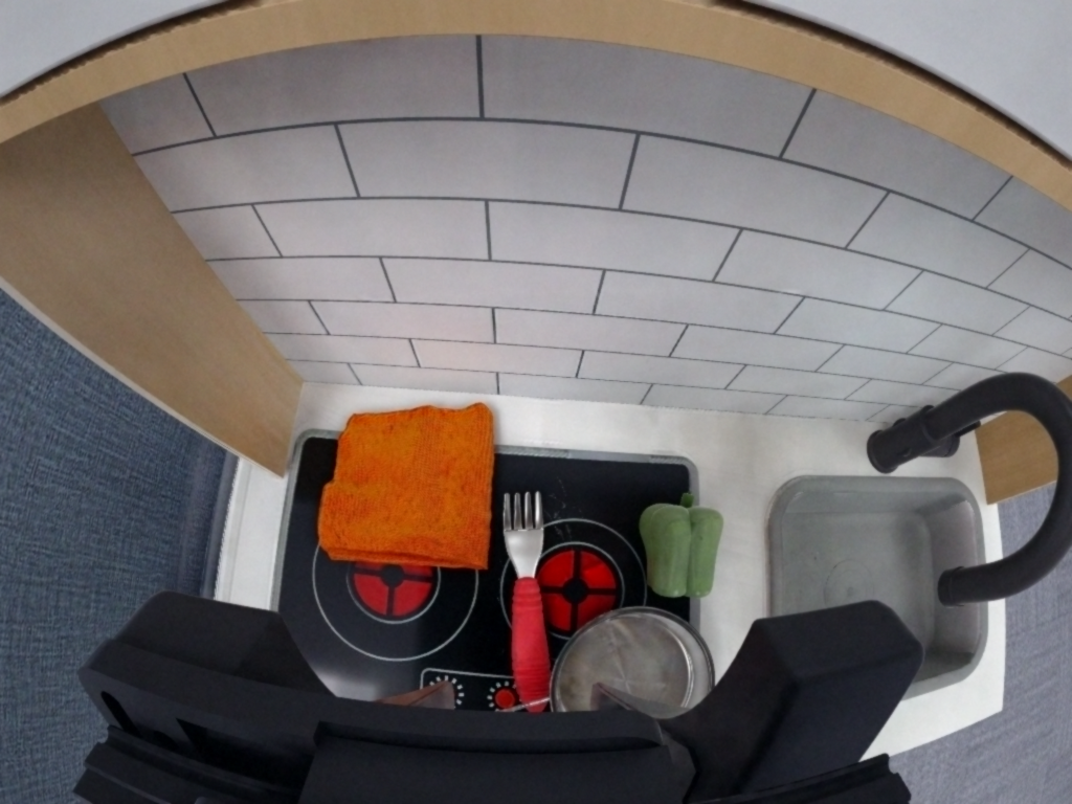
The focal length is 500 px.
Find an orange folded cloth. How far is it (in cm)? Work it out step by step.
Position in the image: (433, 492)
Endpoints: (402, 564), (409, 409)
Size in the image = √((409 − 402)² + (564 − 409)²) = 155 px
True size ≈ 10.1 cm
Depth = focal length × true size / size in the image = 500 × 10.1 / 155 = 32.6 cm
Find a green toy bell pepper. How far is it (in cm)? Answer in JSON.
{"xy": [680, 549], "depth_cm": 26.1}
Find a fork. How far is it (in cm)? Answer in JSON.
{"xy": [529, 601], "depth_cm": 27.7}
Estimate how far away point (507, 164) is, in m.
0.156
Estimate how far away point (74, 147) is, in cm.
10.4
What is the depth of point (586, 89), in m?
0.126
